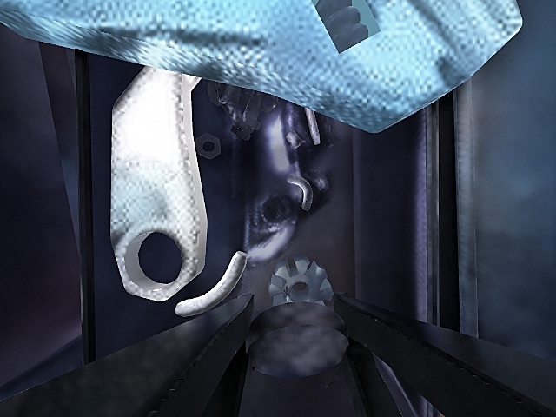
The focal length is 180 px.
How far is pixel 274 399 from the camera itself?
62 millimetres

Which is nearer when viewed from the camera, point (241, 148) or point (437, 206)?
point (437, 206)

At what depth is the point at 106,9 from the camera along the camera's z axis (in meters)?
0.038

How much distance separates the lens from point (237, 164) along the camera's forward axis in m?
0.100

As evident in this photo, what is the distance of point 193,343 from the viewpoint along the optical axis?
25 mm

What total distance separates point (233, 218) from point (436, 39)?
0.314 feet

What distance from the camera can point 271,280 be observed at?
0.301 ft

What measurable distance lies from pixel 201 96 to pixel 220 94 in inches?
1.21

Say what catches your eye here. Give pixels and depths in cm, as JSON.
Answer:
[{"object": "silver toothed disc", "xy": [313, 291], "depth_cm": 8.8}]

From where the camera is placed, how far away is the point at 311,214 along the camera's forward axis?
0.100m

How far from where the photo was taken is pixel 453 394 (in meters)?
0.022

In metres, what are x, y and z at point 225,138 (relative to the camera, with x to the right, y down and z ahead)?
(-0.029, -0.039, 0.100)

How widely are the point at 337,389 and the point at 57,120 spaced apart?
0.283m

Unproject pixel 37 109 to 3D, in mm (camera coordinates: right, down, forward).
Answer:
(-123, -51, 91)

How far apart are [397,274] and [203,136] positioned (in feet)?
0.342

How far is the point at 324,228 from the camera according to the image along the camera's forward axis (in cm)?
10.0

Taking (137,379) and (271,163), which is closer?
(137,379)

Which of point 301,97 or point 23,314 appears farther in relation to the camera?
point 23,314
